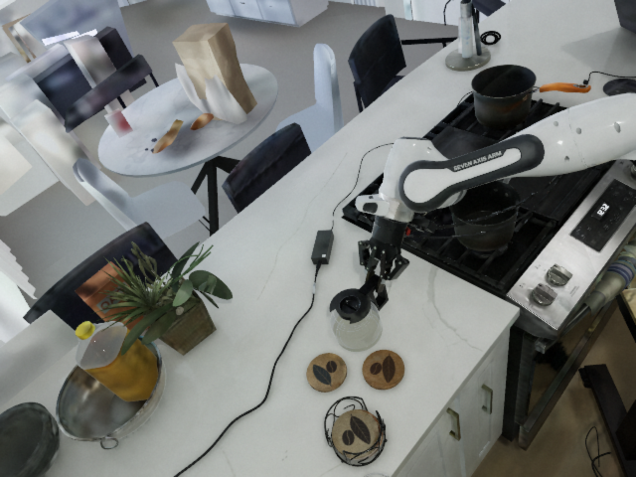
Query: the depth at the range knob at pixel (559, 279)? [cm]
Result: roughly 110 cm
Query: At what distance from the camera does the metal bowl at pixel (81, 412) appear? [cm]
Result: roughly 116 cm
Query: How far is the coffee carafe at pixel (359, 325) from me, looking through this camera? [cm]
Result: roughly 103 cm
Query: What's the depth to the point at (268, 441)? [cm]
Result: roughly 103 cm
Query: Could you estimate how much farther the pot at pixel (501, 89) is from the camera than the point at (90, 289)? [cm]
Result: roughly 37 cm
Query: What depth does the camera see the point at (593, 357) at? [cm]
Result: roughly 187 cm
Query: Distance from camera: which is greater, the point at (581, 438) or the point at (500, 385)?
Result: the point at (581, 438)
